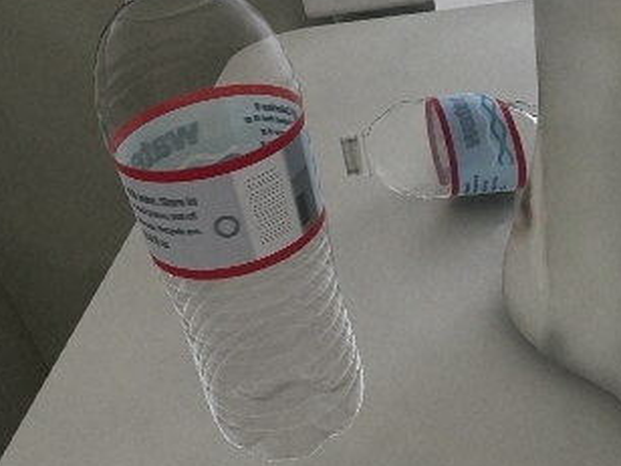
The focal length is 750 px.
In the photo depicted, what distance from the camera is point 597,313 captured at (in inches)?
11.20

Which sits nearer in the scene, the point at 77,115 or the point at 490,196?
the point at 490,196

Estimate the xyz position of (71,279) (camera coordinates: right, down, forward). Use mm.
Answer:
(-333, 66, 1119)

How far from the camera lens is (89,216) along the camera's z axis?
1056 millimetres

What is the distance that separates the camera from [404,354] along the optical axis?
1.129ft

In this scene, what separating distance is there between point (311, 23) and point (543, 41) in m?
0.64

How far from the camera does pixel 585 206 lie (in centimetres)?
27.5

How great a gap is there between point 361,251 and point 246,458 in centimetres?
14.7

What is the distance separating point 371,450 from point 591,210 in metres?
0.13

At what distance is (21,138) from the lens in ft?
3.28

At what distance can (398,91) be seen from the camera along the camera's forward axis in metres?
0.60

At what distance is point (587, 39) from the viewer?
24.4 centimetres

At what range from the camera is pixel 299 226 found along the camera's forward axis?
25.3cm

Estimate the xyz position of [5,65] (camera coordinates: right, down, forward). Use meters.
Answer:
(-0.354, -0.197, 0.947)

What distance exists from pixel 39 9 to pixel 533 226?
0.76 metres

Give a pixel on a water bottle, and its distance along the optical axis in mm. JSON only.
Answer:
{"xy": [224, 204], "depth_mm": 236}
